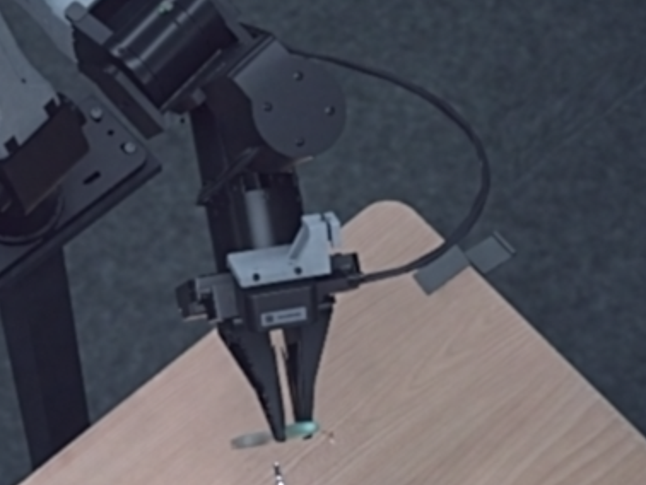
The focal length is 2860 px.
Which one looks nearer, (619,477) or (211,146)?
(211,146)

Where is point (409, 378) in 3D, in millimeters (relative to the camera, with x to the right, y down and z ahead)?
(62, 97, 2046)

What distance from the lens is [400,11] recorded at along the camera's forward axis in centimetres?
289.5

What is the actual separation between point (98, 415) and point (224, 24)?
42.18 inches

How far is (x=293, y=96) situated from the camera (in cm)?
160.0

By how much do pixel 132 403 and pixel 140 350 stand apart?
68.9 cm

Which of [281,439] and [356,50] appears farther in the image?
[356,50]

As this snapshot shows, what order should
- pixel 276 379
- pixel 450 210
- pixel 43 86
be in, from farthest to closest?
pixel 450 210 > pixel 43 86 > pixel 276 379

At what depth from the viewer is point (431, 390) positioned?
204.2cm

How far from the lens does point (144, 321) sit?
273.7 cm

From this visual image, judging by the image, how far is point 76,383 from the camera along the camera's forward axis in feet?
7.779

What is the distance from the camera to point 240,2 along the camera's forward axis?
9.510 feet

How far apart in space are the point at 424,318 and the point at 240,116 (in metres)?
0.489

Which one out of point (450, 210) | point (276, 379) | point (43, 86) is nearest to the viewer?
point (276, 379)

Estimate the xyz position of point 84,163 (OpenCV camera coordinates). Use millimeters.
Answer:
(-176, -59, 2109)

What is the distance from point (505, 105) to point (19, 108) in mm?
990

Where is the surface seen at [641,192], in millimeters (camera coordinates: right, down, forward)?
(311, -49, 2803)

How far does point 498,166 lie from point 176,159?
31.6 centimetres

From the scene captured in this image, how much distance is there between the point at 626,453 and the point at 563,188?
2.649 feet

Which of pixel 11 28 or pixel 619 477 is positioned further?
pixel 11 28

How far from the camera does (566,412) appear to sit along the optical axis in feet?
6.680

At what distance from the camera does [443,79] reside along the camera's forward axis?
2859 mm

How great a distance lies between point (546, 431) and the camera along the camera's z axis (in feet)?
6.658
